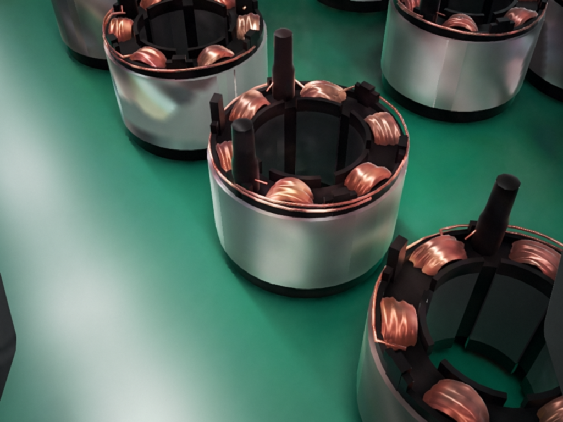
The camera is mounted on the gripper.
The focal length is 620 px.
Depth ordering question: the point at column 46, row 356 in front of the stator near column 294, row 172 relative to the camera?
yes
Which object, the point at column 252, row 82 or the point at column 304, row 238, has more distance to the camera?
the point at column 252, row 82
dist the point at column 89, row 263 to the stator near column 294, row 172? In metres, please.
0.062 meters
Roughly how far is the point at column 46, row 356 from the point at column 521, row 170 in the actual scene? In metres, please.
0.146 meters
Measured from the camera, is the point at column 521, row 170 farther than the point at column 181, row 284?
yes
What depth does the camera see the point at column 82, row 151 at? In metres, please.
0.199 meters
